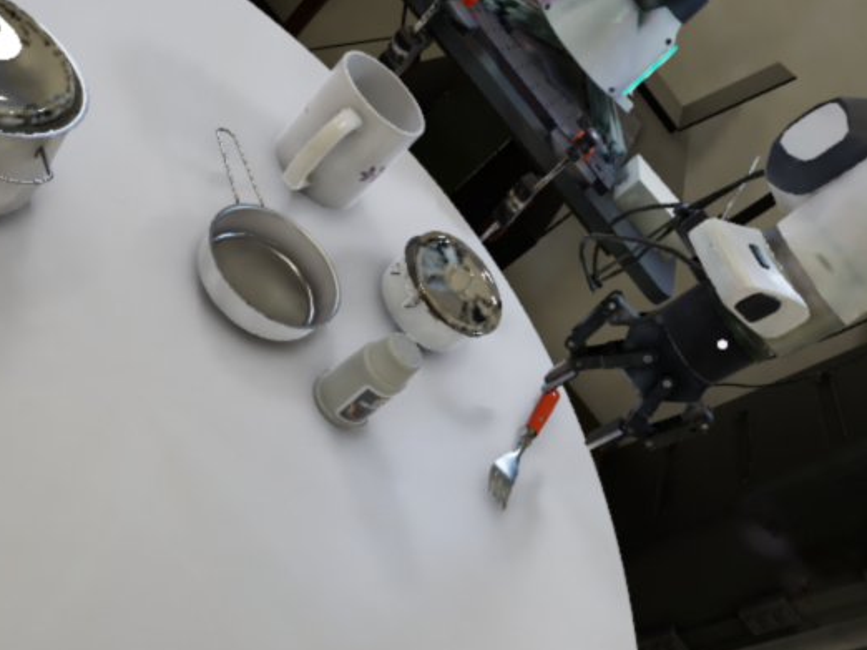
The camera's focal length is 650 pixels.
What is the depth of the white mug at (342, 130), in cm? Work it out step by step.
True size ≈ 7.9 cm
Opposite edges: (309, 98), (384, 171)
Size in pixels = √((384 − 309)² + (171 − 98)²) = 105 px
Depth = focal length × true size ÷ size in pixels = 650 × 7.9 ÷ 105 = 48.9 cm
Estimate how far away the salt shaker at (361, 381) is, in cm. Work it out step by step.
True size ≈ 7.9 cm
Opposite edges: (322, 416), (411, 338)
Size in pixels = √((411 − 322)² + (416 − 338)²) = 118 px
Depth = focal length × true size ÷ size in pixels = 650 × 7.9 ÷ 118 = 43.5 cm
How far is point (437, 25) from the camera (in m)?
0.668
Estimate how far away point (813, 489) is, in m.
1.319
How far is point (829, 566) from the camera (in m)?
1.381
